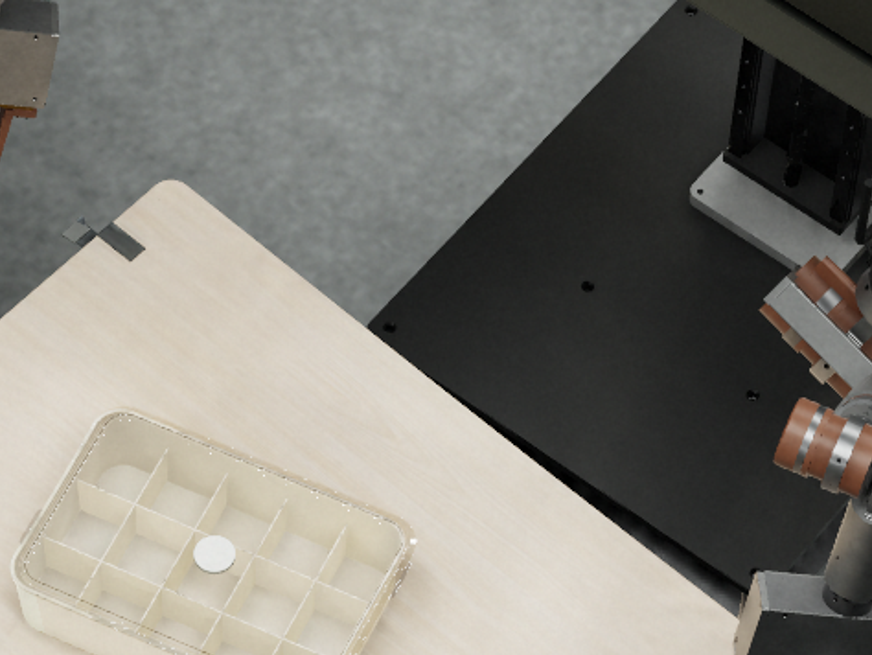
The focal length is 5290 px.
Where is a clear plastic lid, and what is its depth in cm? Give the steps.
Pixel: (282, 584)
Endpoints: (55, 488), (375, 623)
Size in the image = √((375 − 55)² + (623 − 488)²) = 347 px
Actual size ≈ 30.2 cm
Distance = focal length × actual size ÷ size in the image = 5290 × 30.2 ÷ 347 = 460.4 cm
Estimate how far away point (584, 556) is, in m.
4.597
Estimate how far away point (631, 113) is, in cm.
515.5
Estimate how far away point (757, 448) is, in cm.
495.5
